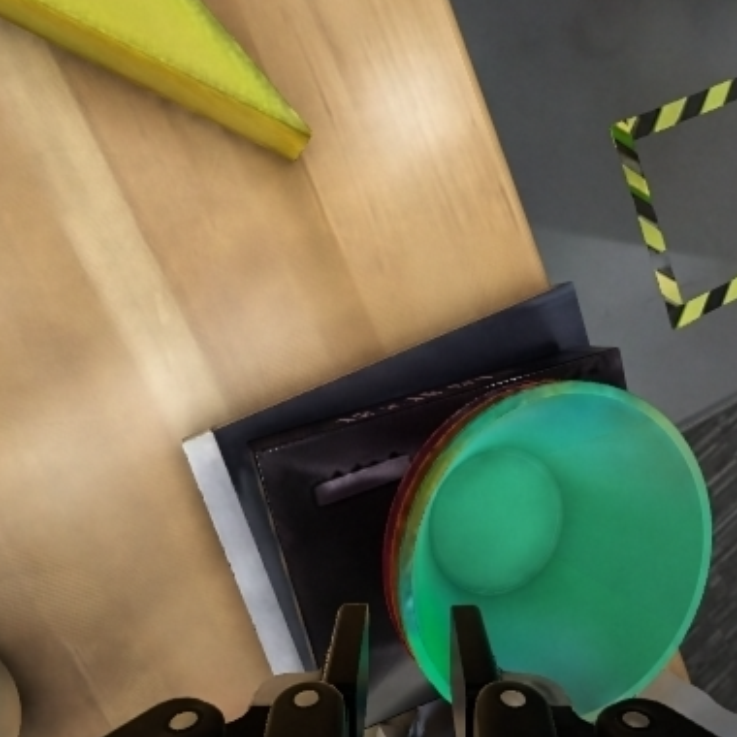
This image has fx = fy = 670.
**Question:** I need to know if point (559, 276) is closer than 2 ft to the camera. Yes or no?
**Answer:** no

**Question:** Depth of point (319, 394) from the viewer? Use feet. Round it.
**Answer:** 1 ft

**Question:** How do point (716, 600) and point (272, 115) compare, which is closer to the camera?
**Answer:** point (272, 115)

